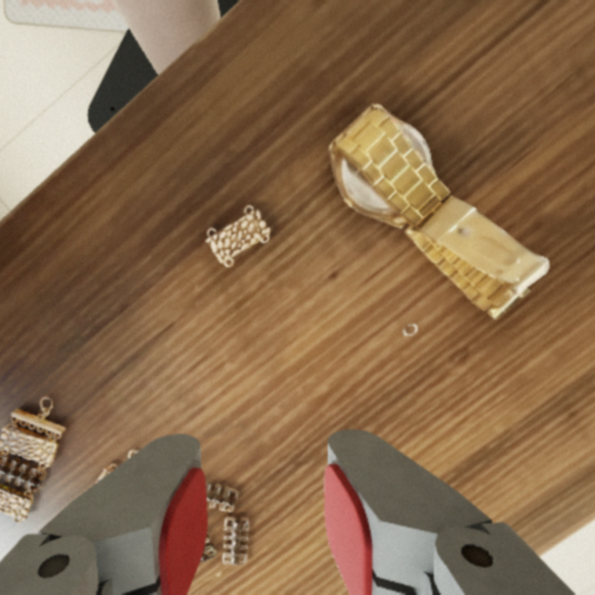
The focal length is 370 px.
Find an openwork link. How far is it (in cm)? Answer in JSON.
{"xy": [237, 530], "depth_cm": 19.4}
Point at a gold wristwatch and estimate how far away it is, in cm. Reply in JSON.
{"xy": [373, 145], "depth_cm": 15.5}
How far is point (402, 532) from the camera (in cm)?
8.8
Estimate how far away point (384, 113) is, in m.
0.154
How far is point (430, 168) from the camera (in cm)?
15.8
